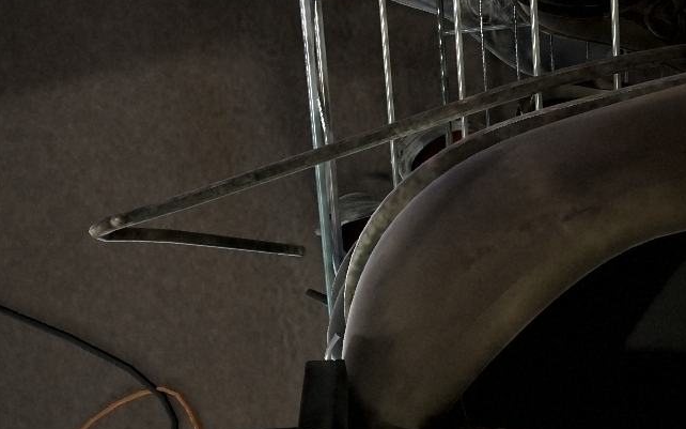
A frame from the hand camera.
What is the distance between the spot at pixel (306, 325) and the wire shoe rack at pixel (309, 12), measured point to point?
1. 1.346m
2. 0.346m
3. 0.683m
3
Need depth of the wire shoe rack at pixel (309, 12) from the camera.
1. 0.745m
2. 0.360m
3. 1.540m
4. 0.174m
2
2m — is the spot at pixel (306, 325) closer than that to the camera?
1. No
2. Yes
2
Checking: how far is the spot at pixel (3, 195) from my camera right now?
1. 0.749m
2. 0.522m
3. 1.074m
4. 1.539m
3
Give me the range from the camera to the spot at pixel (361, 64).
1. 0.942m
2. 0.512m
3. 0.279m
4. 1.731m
1
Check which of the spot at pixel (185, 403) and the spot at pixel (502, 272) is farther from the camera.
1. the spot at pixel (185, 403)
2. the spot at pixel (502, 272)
1
